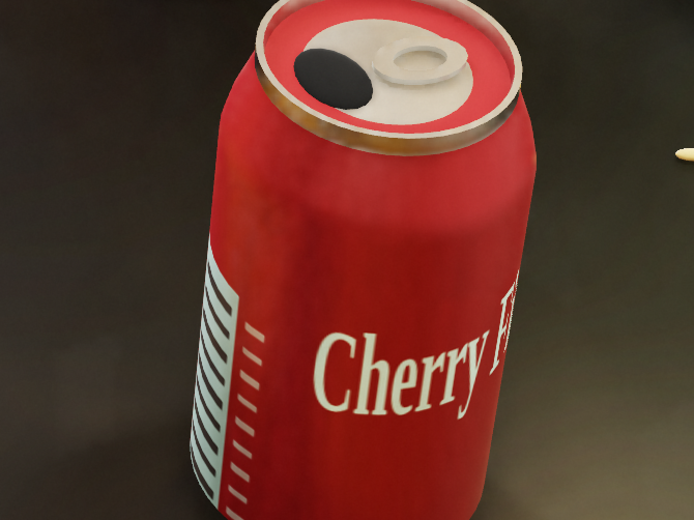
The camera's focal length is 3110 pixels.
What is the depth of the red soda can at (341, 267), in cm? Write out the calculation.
Actual span ≈ 6.5 cm
Opposite edges: (207, 255), (517, 283)
Span in the image = √((517 − 207)² + (283 − 255)²) = 311 px
Depth = focal length × actual span ÷ span in the image = 3110 × 6.5 ÷ 311 = 65.0 cm
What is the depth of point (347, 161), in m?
0.615
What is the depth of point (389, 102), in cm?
62.7
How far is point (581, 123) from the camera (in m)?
0.821
